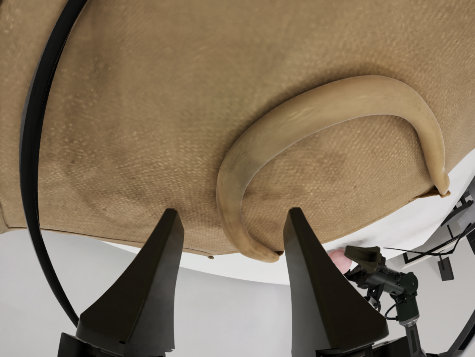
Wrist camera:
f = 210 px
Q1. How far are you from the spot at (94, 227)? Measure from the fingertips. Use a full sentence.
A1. The gap from the gripper tips to the spot at (94, 227) is around 121 mm.

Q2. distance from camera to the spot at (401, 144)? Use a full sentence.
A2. In camera coordinates, the spot at (401, 144) has a depth of 89 mm.

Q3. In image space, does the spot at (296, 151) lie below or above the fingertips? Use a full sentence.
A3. The spot at (296, 151) appears above the fingertips in the camera image.

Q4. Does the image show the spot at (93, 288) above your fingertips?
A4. No.

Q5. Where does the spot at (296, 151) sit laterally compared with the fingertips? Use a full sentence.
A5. The lateral offset of the spot at (296, 151) from the gripper fingertips is 31 mm right.

